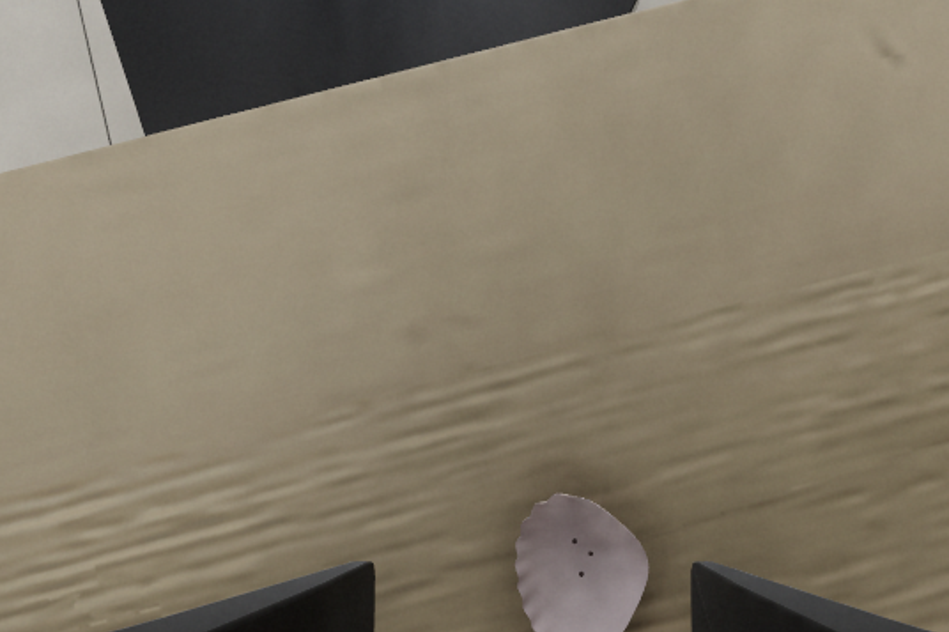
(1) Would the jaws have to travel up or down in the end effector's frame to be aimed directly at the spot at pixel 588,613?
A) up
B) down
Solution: B) down
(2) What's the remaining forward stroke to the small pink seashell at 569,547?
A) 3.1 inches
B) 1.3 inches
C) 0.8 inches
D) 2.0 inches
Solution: B) 1.3 inches
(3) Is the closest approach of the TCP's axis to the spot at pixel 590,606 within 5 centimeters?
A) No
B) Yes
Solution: B) Yes
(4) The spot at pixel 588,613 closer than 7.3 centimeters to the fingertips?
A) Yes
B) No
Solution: A) Yes
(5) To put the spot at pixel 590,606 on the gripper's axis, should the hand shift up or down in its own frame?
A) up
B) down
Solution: B) down
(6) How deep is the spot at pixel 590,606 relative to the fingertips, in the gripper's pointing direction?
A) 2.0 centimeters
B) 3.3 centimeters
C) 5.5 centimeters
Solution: B) 3.3 centimeters
